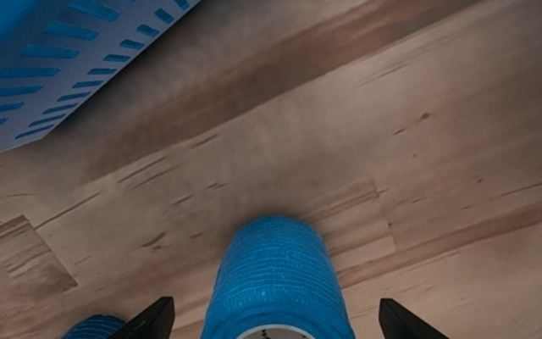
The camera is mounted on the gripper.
The spot at (494, 102) — depth? 96mm
Tell me how far into the scene the spot at (83, 91) sits, measured from the camera. 84mm
Give me the depth of the spot at (128, 197). 110mm
What's the depth of the spot at (423, 200) in this frame? 108mm
